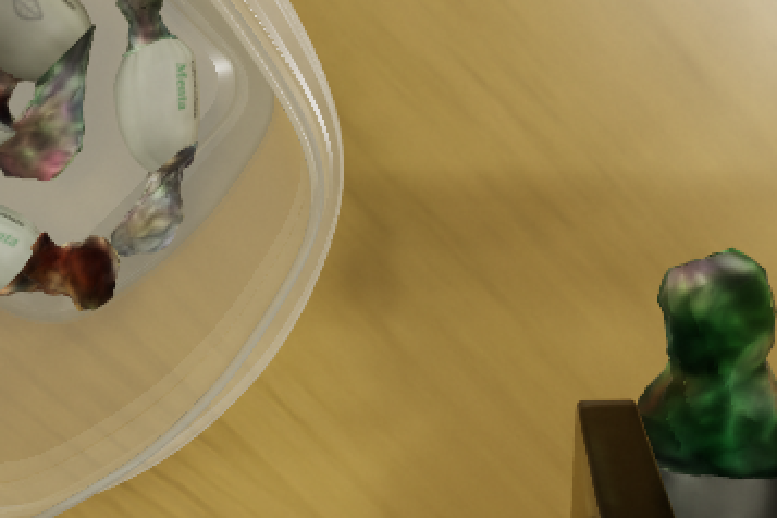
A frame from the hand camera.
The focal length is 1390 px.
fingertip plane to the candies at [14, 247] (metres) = 0.11
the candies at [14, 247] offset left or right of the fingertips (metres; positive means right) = -0.12
